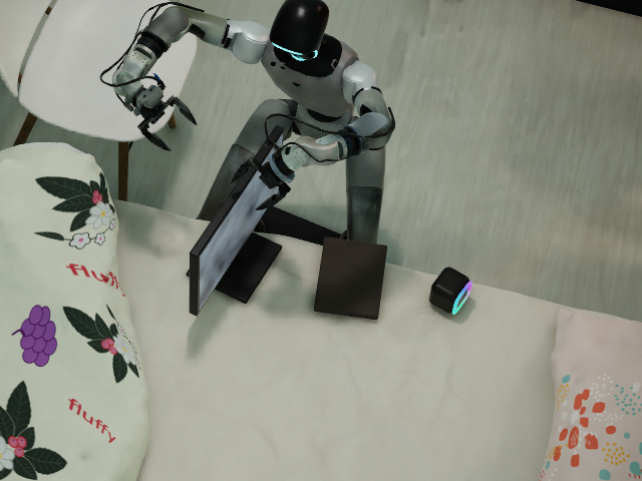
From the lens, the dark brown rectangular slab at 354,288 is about 4.47 meters away.
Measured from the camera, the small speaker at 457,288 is 4.41 meters away.
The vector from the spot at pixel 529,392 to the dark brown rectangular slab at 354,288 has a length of 0.47 meters.
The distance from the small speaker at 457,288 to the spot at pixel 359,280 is 0.23 meters.
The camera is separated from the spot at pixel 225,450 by 4.24 meters.
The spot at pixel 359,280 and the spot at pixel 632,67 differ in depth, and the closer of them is the spot at pixel 359,280.
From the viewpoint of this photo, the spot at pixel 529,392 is 4.36 meters away.
